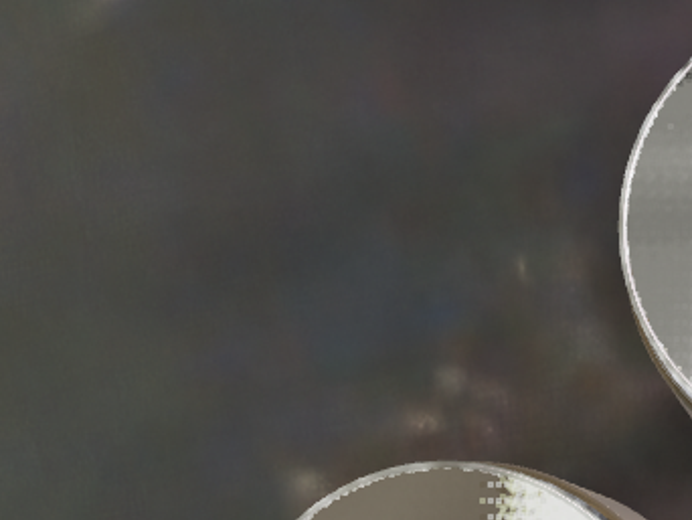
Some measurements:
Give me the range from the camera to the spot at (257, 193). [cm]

42 centimeters

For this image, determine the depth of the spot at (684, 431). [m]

0.39 meters

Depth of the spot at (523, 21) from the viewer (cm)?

42 centimeters

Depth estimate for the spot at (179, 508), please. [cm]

42 centimeters

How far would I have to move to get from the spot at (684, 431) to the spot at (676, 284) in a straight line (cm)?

12 centimeters

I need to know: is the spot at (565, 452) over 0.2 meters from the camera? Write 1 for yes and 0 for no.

1

